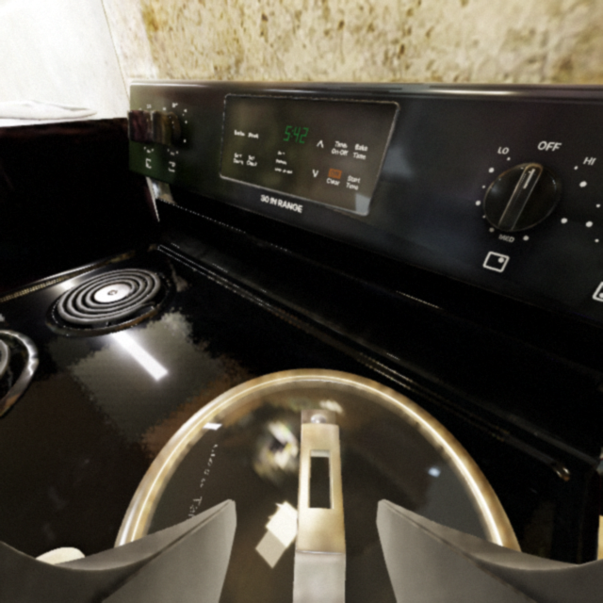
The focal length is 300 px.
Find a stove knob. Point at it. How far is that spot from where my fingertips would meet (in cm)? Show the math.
Where the fingertips would meet: pixel (306, 509), depth ≈ 11.4 cm
Stove knob: pixel (168, 129), depth ≈ 45.1 cm
Ahead = object depth - fingertip depth = 45.1 - 11.4 = 33.7 cm
Right of the fingertips ≈ -19.9 cm
Down from the fingertips ≈ -33.3 cm
Straight-line distance = √(ahead² + right² + down²) = √(33.7² + (-19.9)² + (-33.3)²) = 51.4 cm
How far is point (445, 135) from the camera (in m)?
0.250
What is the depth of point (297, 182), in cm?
34.5
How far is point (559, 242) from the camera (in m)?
0.220
